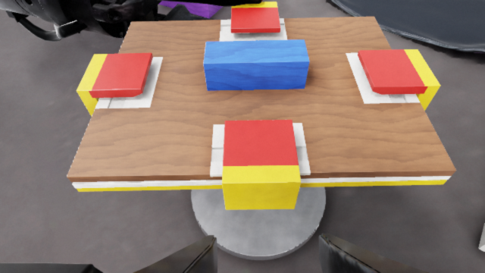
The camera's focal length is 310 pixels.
The spot at <274, 226> is on the left or the right of the end effector? Answer: right
Fingertips to the spot at <97, 230>: how far? Round it. Write numbers in words. Answer: fifteen centimetres
Which way to the spot at <382, 229> from the tool tip, left or right? Answer: right
how far ahead of the gripper tips is the spot at <274, 226> along its axis
Round it. Write numbers in words. Answer: nine centimetres
